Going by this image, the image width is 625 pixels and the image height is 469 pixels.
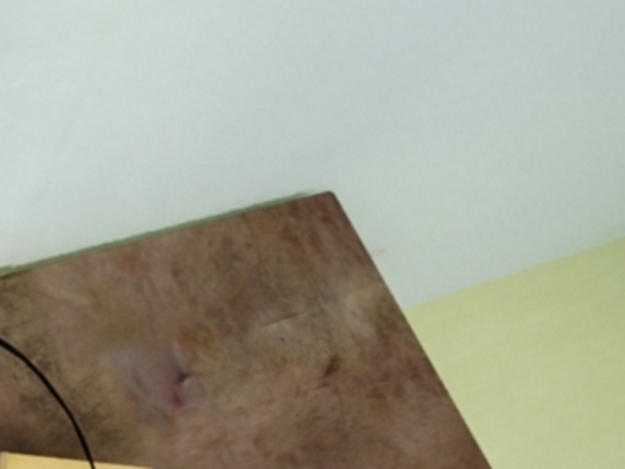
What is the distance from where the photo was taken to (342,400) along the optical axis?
3.864 ft

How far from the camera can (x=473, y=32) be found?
118.1 centimetres

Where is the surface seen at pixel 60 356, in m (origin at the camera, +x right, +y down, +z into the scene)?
(-0.269, 0.130, 1.058)

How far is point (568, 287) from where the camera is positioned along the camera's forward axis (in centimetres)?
246.9

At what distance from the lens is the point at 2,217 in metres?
1.011

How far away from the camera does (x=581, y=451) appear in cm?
223.8

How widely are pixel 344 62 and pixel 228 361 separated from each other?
34.9 centimetres

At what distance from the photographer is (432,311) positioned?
2.268 m

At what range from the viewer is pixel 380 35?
107.6cm

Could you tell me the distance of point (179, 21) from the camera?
0.867 metres

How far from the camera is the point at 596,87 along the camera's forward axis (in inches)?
61.00

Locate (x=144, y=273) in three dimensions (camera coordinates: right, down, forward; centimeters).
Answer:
(-19.3, 4.4, 115.5)

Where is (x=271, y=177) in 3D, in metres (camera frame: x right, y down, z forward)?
(-0.053, -0.070, 1.263)

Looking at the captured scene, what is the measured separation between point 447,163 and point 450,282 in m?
0.718
